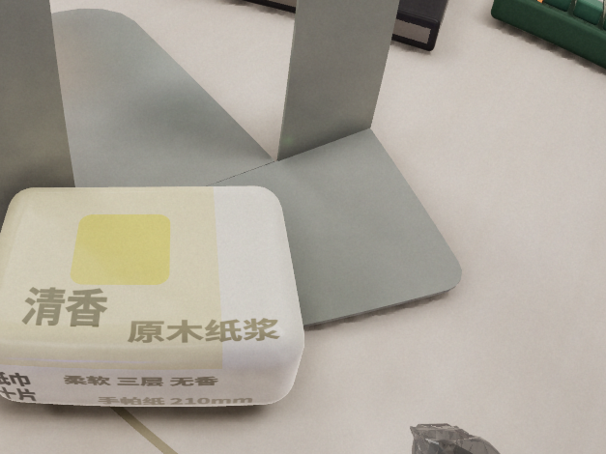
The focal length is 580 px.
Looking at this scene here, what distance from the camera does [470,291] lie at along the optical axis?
17.1 cm

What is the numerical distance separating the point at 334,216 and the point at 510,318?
0.207 ft

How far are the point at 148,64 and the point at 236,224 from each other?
5.07 inches

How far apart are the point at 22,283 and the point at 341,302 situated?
0.272ft

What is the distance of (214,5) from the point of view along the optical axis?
0.28m

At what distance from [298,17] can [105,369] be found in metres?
0.11

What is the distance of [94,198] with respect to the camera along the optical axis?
5.16 inches

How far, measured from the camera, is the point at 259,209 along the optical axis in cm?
13.6

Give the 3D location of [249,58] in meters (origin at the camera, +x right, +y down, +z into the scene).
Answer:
(-0.023, -0.075, 0.247)

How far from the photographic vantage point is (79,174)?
0.582ft

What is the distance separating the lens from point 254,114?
218 mm

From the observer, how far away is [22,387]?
110 millimetres

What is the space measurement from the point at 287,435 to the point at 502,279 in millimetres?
85

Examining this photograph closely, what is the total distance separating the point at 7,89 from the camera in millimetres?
116

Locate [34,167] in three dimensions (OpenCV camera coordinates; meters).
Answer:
(-0.068, -0.015, 0.135)

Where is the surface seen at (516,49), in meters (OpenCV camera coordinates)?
(0.121, -0.093, 0.294)

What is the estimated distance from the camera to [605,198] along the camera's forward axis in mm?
213
